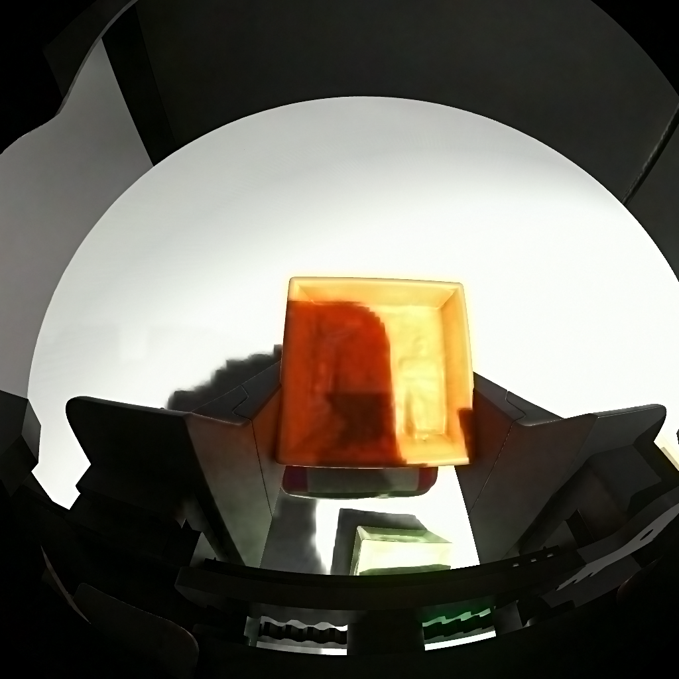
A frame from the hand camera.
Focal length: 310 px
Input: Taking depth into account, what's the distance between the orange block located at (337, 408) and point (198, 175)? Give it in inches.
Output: Just about 17.4 in.
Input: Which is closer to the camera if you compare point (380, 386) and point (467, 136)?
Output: Looks like point (380, 386).
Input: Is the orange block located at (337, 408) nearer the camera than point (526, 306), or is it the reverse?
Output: The orange block located at (337, 408), by the look of it.
